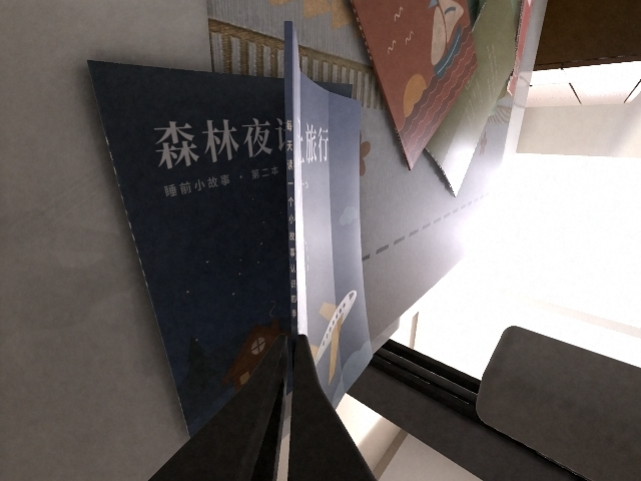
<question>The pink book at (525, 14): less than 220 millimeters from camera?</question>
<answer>No</answer>
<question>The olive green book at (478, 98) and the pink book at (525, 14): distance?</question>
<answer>Approximately 297 millimeters</answer>
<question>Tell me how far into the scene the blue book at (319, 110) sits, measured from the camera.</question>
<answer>Approximately 180 millimeters</answer>
